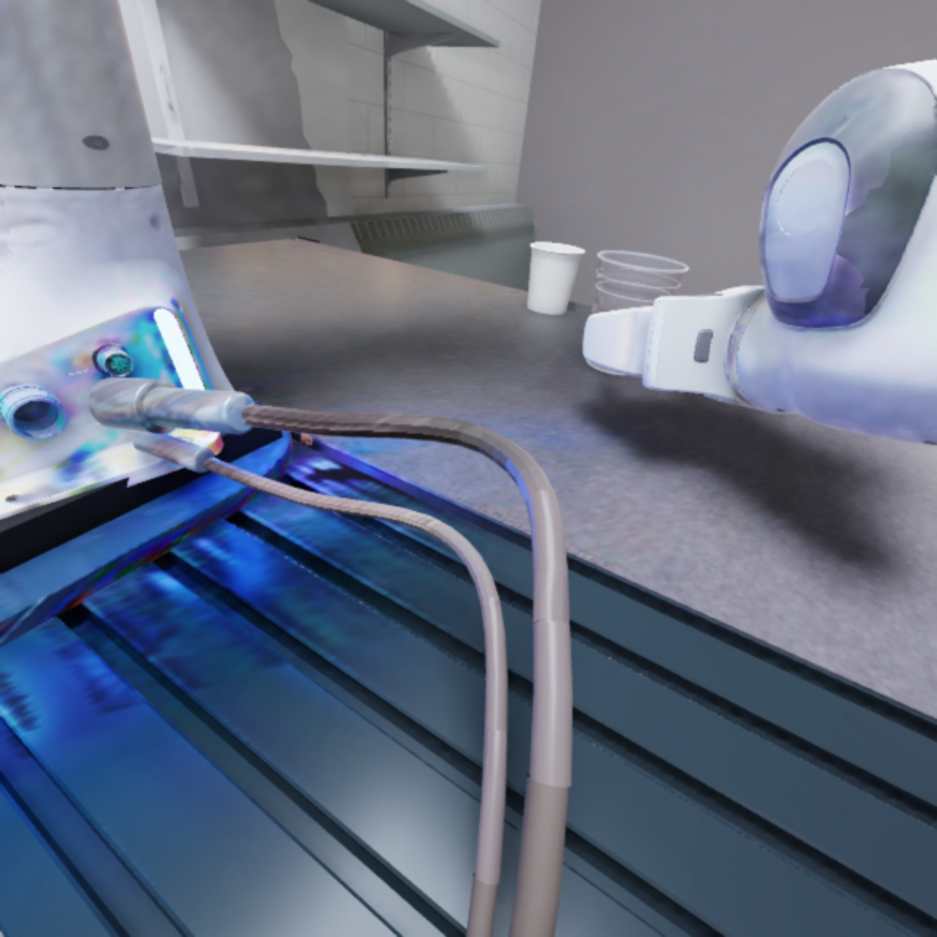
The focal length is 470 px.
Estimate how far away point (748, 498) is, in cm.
35.9
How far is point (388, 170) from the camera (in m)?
1.704
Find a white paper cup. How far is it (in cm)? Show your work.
Pixel: (554, 293)
Edge pixels: (551, 314), (557, 243)
Apparent size = sqrt((557 - 551)^2 + (314 - 243)^2) = 71 px
Actual size: about 11.9 cm
Distance from the camera = focal length * actual size / apparent size = 470 * 11.9 / 71 = 78.8 cm
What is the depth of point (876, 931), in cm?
15.6
